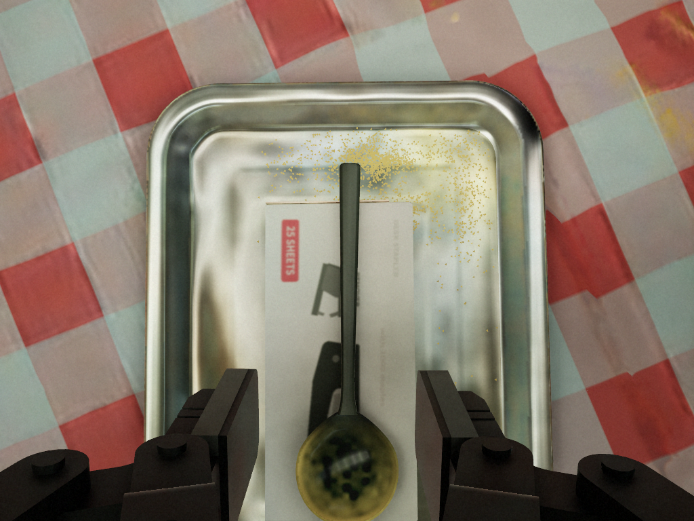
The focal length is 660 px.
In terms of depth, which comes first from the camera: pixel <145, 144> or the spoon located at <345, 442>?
The spoon located at <345, 442> is closer.
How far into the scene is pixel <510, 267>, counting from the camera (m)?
Approximately 0.31 m.
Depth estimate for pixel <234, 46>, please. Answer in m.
About 0.32 m from the camera.
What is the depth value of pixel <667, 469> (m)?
It's 0.31 m away.
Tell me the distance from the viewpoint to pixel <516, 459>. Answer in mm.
It's about 109 mm away.
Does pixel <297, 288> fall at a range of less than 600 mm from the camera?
Yes.
